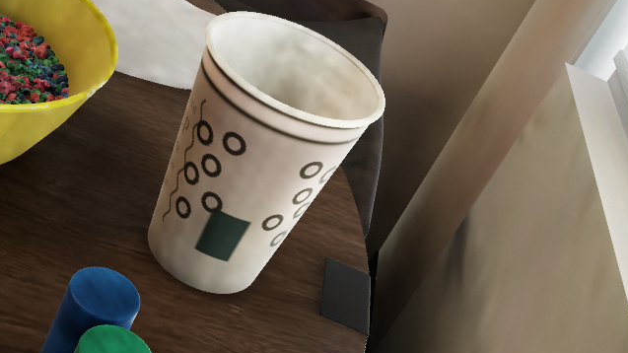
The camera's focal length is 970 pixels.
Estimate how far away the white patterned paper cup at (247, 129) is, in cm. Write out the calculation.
Actual size ≈ 14.0 cm
Opposite edges: (152, 253), (321, 35)
Size in the image = √((321 - 152)² + (253 - 35)²) = 276 px
Depth = focal length · actual size / size in the image = 970 · 14.0 / 276 = 49.2 cm
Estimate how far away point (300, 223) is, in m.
0.57
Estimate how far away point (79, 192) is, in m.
0.52
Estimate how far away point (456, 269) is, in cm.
167.0
